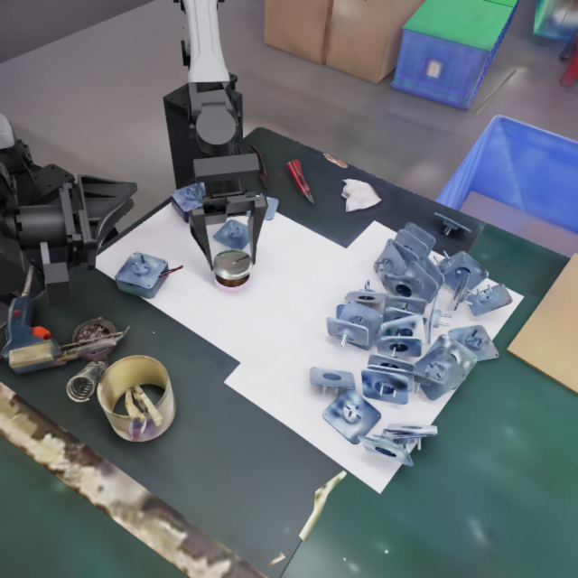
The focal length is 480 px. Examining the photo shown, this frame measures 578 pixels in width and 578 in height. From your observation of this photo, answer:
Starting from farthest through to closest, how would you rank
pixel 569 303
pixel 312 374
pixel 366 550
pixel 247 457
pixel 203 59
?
pixel 569 303, pixel 203 59, pixel 312 374, pixel 247 457, pixel 366 550

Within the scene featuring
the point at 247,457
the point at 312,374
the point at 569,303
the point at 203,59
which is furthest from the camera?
the point at 569,303

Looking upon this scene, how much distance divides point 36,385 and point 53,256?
35.0 centimetres

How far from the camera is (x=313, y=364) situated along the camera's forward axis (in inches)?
29.16

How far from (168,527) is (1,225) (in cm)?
40.9

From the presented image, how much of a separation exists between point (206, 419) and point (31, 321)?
32.8 centimetres

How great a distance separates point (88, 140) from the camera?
2.269 m

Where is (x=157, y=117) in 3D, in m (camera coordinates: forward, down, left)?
(2.423, -0.858, 0.659)

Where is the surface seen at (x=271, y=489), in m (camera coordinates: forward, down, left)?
(0.621, 0.257, 0.023)

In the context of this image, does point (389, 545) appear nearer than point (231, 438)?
Yes

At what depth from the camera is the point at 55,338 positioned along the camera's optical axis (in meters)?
0.742

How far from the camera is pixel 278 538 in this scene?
1.919 feet

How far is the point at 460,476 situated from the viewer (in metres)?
0.647

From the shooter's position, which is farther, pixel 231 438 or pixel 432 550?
pixel 231 438

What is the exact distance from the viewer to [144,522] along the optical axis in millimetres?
587

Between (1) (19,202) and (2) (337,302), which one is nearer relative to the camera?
(2) (337,302)

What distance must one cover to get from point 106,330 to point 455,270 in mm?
592

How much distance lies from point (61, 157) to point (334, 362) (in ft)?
6.345

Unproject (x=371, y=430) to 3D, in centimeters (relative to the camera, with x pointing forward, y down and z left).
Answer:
(67.9, 19.9, -11.6)

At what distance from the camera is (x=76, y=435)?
649 millimetres

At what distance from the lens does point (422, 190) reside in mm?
2191

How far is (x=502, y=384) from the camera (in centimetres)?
74.0

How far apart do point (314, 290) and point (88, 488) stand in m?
0.447
